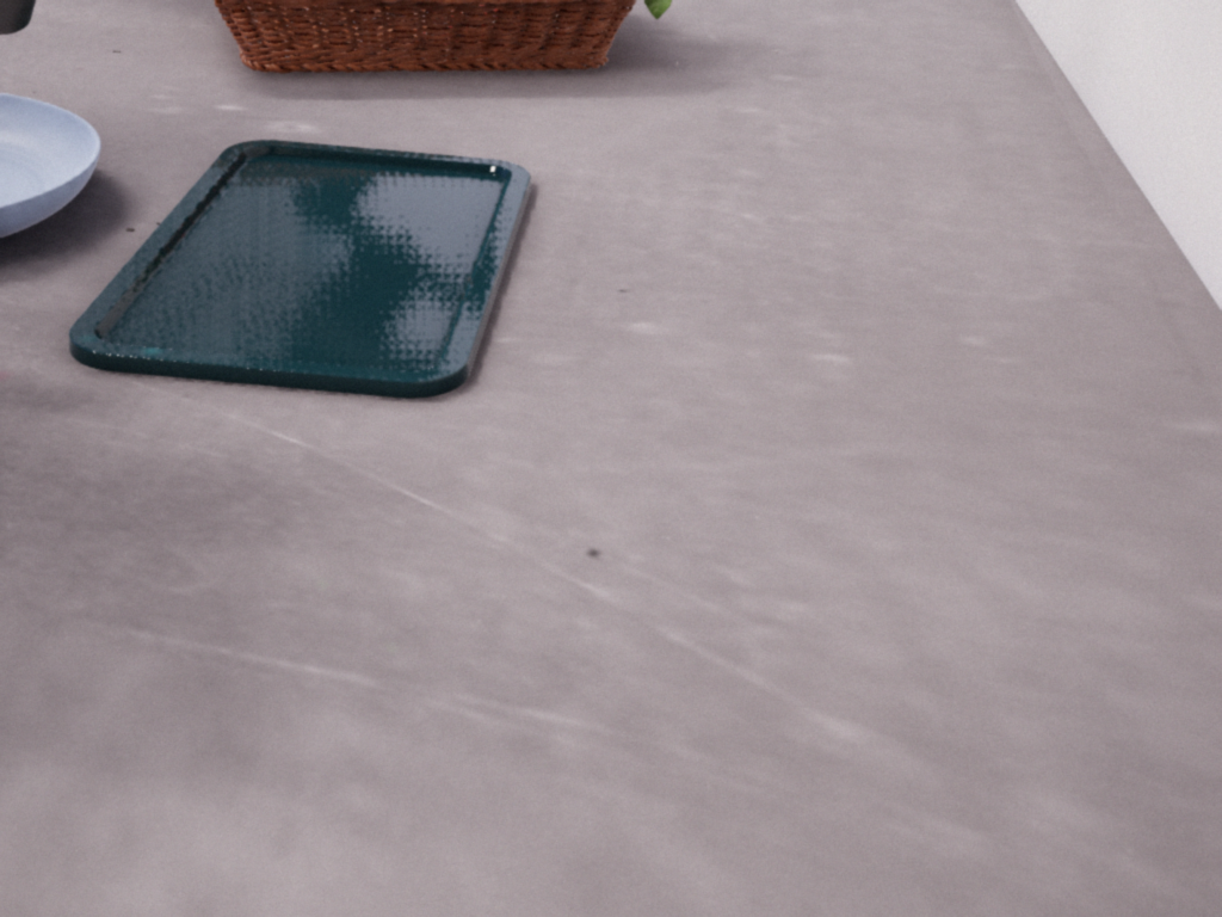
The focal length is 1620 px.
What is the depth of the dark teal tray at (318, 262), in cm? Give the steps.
True size ≈ 16.5 cm
Opposite edges: (137, 250), (499, 283)
Apparent size = √((499 − 137)² + (283 − 250)²) = 364 px
Depth = focal length × true size / apparent size = 1620 × 16.5 / 364 = 73.4 cm
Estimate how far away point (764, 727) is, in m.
0.477
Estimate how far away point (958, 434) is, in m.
0.647
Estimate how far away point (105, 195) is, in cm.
80.9
